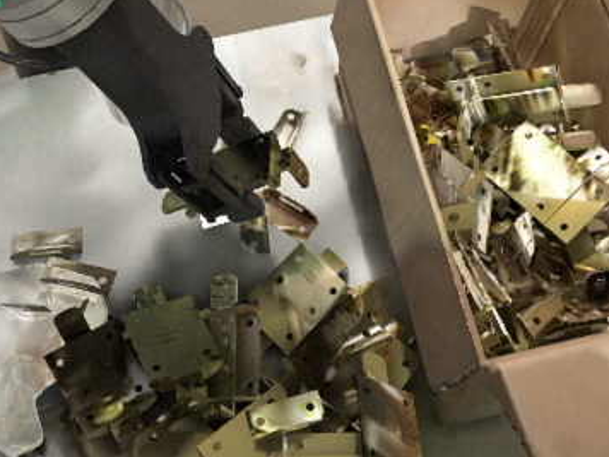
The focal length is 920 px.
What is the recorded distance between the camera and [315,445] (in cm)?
48.3

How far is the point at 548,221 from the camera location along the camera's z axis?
0.496m

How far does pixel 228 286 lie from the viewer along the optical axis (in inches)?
20.91

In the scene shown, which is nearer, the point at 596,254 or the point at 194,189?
the point at 194,189

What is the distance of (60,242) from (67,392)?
99 millimetres

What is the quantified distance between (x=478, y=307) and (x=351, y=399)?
3.34 inches

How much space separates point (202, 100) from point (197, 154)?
0.115 feet

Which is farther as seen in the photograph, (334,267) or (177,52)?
(334,267)

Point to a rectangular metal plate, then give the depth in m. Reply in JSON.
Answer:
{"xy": [531, 166], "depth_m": 0.510}

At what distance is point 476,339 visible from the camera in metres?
0.418

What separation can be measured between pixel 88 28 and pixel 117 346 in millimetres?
193

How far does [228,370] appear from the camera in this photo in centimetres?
51.1

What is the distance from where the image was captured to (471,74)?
1.977ft

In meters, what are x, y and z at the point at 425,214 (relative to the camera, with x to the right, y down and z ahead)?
(0.060, -0.007, 0.456)

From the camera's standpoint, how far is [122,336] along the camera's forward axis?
0.510 meters

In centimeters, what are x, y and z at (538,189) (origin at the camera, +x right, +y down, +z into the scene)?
(13.0, -2.2, 50.4)

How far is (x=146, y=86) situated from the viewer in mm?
410

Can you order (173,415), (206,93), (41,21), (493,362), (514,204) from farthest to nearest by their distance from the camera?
(514,204)
(173,415)
(206,93)
(493,362)
(41,21)
